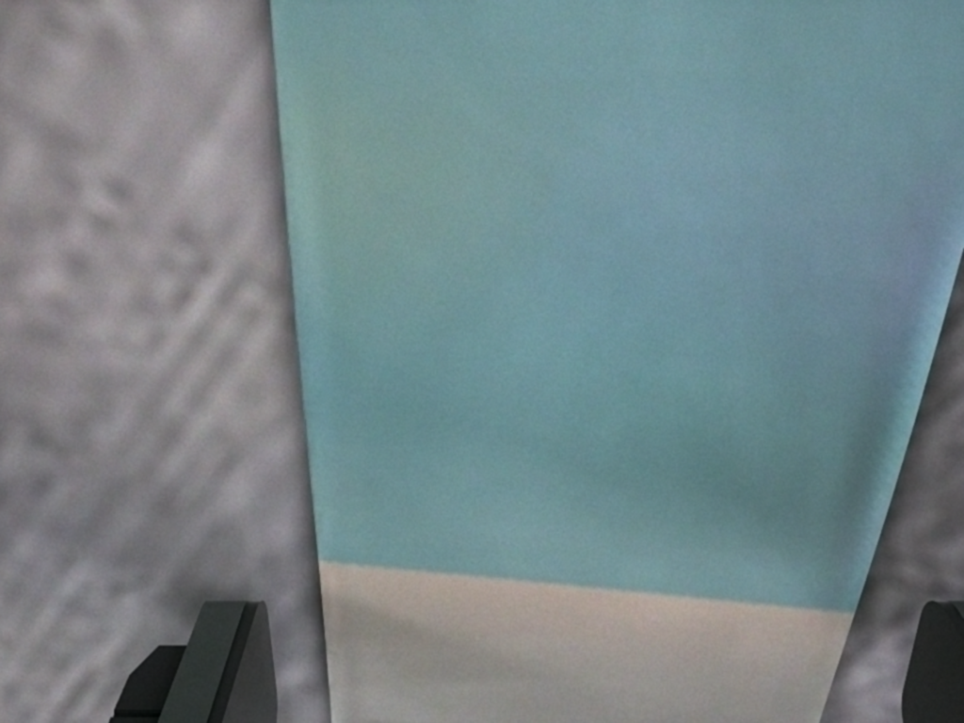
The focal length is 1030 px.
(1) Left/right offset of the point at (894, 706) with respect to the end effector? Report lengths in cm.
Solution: right: 4.6 cm
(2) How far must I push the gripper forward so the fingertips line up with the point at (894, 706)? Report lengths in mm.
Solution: about 7 mm
